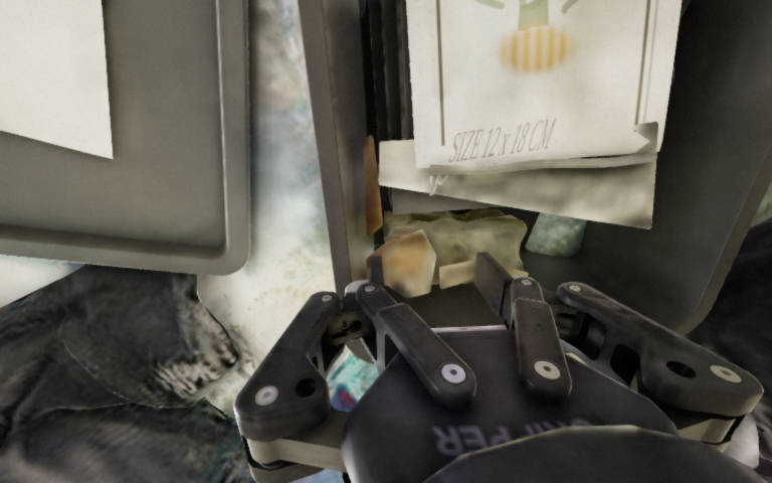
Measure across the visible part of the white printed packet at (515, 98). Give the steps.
Real size ~ 14.4 cm
Opposite edges: (412, 98), (668, 98)
Size in pixels = 668 - 412 = 256 px
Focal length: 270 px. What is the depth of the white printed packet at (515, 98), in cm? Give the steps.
Depth = focal length * real size / size in pixels = 270 * 14.4 / 256 = 15.2 cm
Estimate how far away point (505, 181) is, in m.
0.17
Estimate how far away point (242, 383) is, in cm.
31.2
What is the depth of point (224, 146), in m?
0.21
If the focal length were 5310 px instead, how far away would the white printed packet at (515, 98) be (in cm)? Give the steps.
Depth = focal length * real size / size in pixels = 5310 * 14.4 / 256 = 298.7 cm
